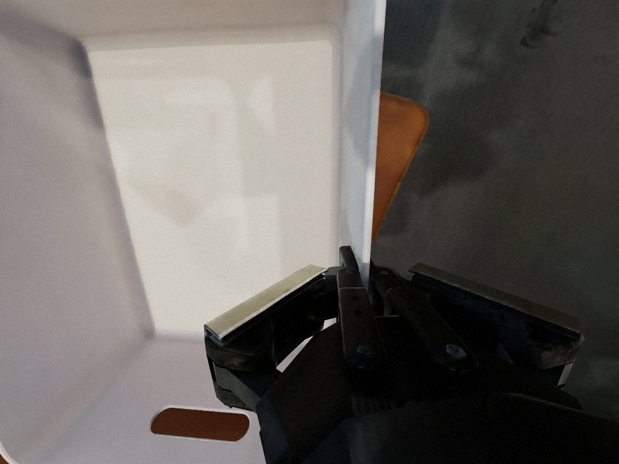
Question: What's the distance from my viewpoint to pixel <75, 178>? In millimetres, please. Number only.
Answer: 256

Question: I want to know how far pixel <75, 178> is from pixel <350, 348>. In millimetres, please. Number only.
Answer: 323

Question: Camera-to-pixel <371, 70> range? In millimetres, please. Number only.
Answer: 100

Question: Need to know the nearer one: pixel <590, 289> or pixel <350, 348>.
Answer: pixel <350, 348>

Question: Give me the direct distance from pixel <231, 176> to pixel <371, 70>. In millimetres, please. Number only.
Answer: 212

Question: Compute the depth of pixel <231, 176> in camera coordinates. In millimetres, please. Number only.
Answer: 280

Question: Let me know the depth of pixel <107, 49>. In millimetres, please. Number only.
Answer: 248

